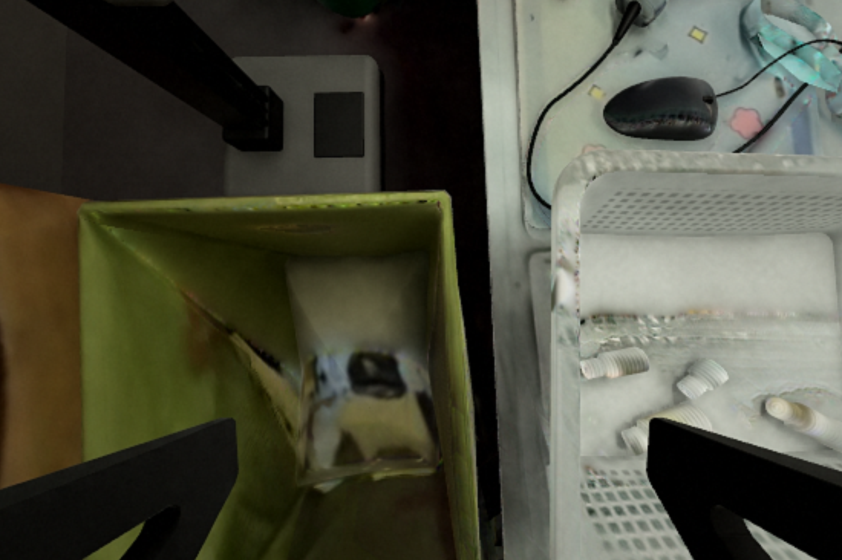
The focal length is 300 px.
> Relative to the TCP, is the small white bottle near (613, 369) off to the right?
yep
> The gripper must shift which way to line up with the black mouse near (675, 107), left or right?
right
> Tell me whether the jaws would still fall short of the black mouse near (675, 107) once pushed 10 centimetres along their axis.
yep
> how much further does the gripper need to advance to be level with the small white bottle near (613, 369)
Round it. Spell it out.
twenty-one centimetres
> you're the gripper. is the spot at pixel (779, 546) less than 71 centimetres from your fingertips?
yep
